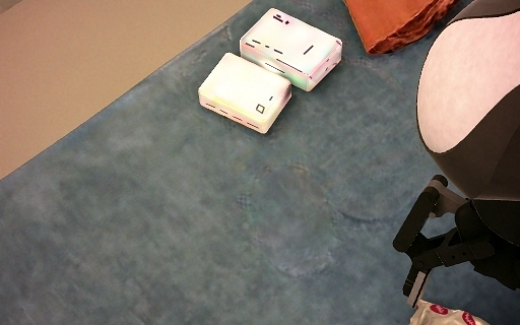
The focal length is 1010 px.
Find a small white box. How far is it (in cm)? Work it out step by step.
Pixel: (254, 106)
Edges: (209, 75), (282, 109)
Span in pixels = √((282 − 209)² + (109 − 75)²) = 81 px
True span ≈ 7.4 cm
Depth = focal length × true span ÷ span in pixels = 1010 × 7.4 ÷ 81 = 92.3 cm
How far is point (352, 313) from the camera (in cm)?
82.9
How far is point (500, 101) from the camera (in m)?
0.440
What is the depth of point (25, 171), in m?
0.914
